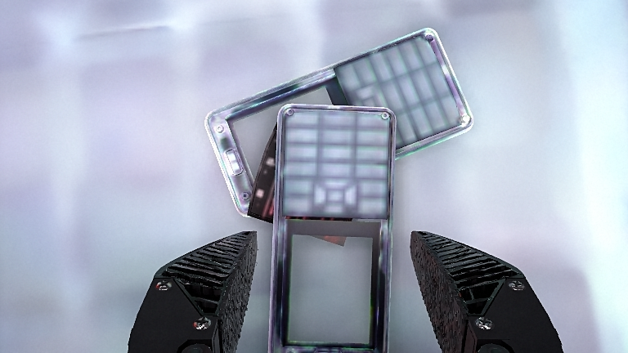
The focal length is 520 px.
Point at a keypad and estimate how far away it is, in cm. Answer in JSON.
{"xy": [414, 80], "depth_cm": 25.9}
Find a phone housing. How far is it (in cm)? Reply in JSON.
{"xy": [321, 295], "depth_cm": 24.6}
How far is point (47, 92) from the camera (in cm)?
26.5
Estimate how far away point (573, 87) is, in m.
0.260
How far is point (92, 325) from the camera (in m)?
0.251
